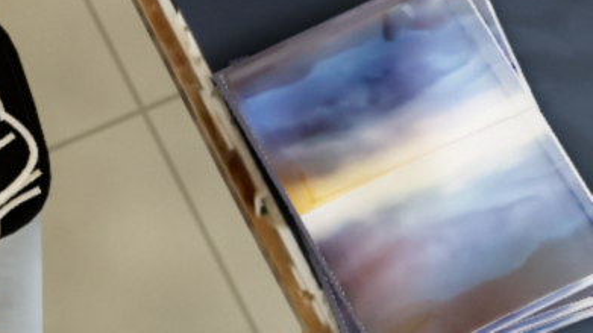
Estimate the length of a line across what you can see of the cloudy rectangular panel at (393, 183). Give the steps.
Real size ≈ 15.4 cm
Opposite edges: (303, 236), (534, 103)
Size in the image = √((534 − 303)² + (236 − 103)²) = 267 px
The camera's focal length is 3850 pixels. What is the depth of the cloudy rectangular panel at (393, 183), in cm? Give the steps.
Depth = focal length × real size ÷ size in the image = 3850 × 15.4 ÷ 267 = 222.1 cm
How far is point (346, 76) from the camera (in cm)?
219.0
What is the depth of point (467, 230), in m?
2.143
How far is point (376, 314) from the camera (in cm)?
212.3
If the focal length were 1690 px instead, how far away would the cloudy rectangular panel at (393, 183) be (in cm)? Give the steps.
Depth = focal length × real size ÷ size in the image = 1690 × 15.4 ÷ 267 = 97.5 cm
